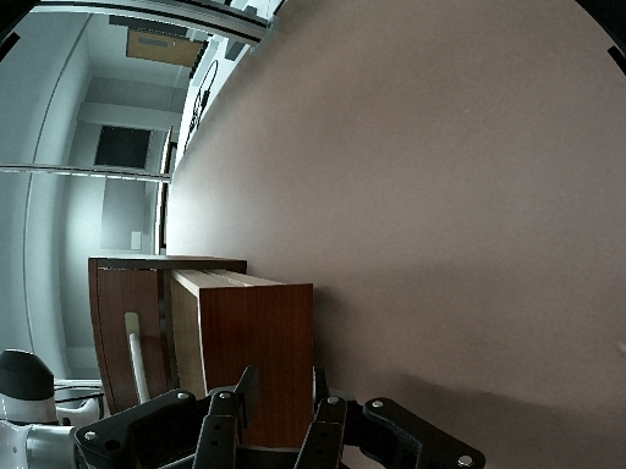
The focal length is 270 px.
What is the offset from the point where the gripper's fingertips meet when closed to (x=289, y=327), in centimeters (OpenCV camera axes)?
(-0.2, -1.6, 5.4)

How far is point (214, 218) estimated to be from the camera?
50.8cm

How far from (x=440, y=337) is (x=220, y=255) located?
40.6cm

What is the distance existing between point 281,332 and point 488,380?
14.5cm

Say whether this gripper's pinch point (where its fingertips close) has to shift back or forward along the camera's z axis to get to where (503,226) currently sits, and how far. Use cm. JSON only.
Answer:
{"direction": "back", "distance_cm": 3.5}

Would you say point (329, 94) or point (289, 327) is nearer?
point (289, 327)

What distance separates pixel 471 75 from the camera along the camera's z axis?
0.387 feet

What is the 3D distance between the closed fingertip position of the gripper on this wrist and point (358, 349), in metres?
0.06

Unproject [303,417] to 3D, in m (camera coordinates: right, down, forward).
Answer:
(-0.008, 0.161, 0.200)

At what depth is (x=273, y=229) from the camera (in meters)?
0.30

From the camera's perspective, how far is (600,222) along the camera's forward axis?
2.66 inches

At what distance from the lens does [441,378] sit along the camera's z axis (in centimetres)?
12.8

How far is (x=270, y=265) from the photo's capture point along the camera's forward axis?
0.985 ft

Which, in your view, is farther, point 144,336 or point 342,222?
point 144,336

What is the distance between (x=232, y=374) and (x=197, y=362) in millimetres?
251

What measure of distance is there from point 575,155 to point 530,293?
0.224 feet

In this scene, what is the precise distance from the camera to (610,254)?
0.207 ft

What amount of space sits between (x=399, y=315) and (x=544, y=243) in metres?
0.10

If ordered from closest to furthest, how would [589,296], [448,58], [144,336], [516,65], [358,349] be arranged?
1. [589,296]
2. [516,65]
3. [448,58]
4. [358,349]
5. [144,336]

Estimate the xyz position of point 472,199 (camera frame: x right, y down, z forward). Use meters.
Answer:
(0.084, -0.018, 0.123)

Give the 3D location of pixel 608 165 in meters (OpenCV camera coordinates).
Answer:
(0.128, -0.030, 0.063)

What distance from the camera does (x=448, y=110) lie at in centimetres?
13.3

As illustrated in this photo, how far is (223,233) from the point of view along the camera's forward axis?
45.4 cm

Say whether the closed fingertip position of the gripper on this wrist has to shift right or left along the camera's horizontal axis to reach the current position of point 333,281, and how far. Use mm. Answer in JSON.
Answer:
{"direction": "right", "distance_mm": 32}

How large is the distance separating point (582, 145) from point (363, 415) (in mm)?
155

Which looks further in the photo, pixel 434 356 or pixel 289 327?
pixel 289 327

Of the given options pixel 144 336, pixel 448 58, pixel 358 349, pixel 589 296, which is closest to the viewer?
pixel 589 296
